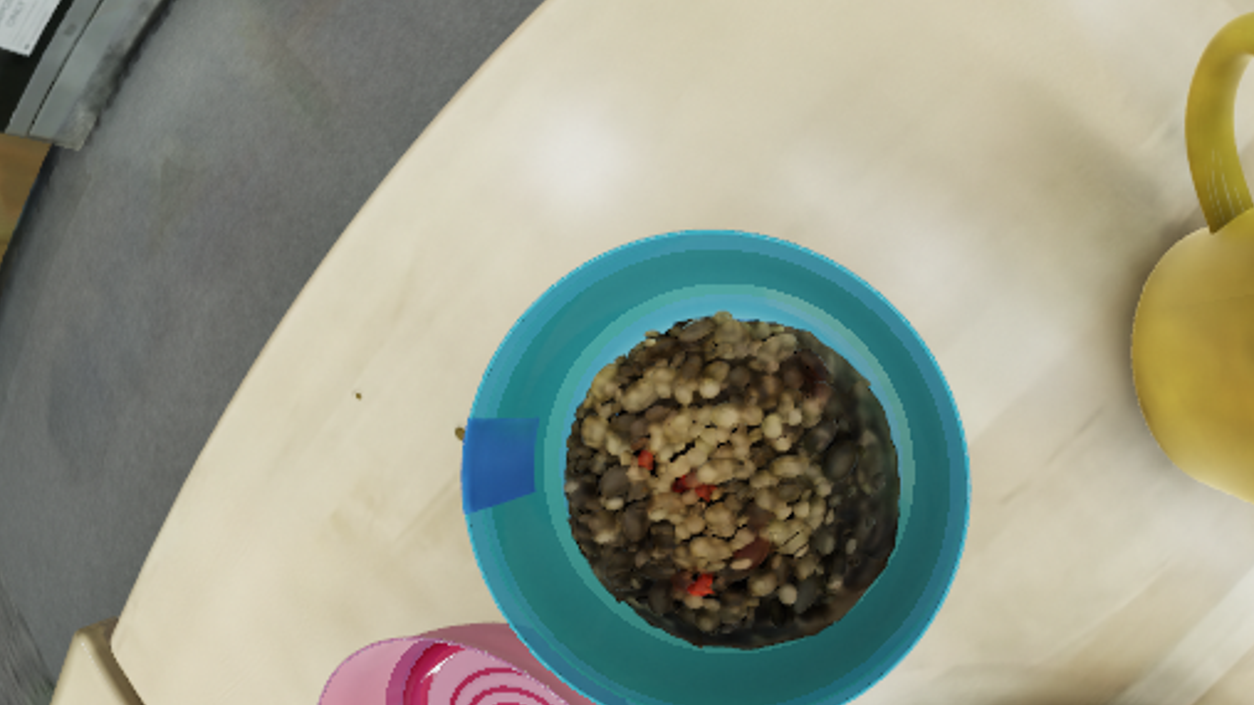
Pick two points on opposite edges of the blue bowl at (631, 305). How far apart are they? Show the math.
Real size ≈ 12.2 cm
Edges: (460, 483), (971, 483)
Apparent size = 971 − 460 = 511 px
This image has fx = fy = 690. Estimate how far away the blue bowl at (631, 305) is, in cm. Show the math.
Distance from the camera = focal length × real size ÷ apparent size = 690 × 12.2 ÷ 511 = 16.5 cm
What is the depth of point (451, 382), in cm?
22.4
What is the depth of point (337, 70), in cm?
129.6
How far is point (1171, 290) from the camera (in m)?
0.144
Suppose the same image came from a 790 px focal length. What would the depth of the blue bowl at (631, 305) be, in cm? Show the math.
Distance from the camera = focal length × real size ÷ apparent size = 790 × 12.2 ÷ 511 = 18.9 cm
